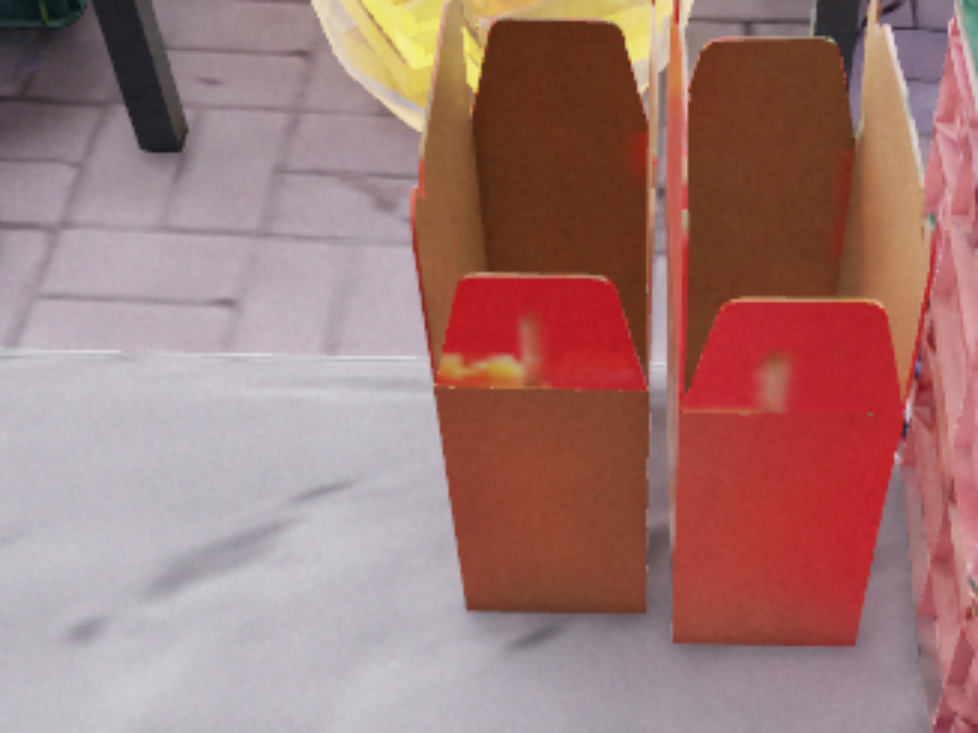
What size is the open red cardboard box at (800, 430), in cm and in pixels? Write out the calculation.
Physical size ≈ 43.6 cm
Opposite edges: (800, 36), (800, 646)
Size in the image = 646 - 36 = 610 px
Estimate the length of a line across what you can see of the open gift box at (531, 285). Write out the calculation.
Physical size ≈ 42.9 cm
Opposite edges: (527, 613), (536, 17)
Size in the image = √((536 - 527)² + (613 - 17)²) = 596 px
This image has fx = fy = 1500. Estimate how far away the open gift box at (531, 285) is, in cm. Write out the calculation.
Depth = focal length · physical size / size in the image = 1500 · 42.9 / 596 = 108.0 cm
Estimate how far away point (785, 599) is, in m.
1.096
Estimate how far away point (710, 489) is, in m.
0.998
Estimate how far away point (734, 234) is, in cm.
117.1
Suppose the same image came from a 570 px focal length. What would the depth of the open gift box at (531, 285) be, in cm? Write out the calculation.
Depth = focal length · physical size / size in the image = 570 · 42.9 / 596 = 41.0 cm
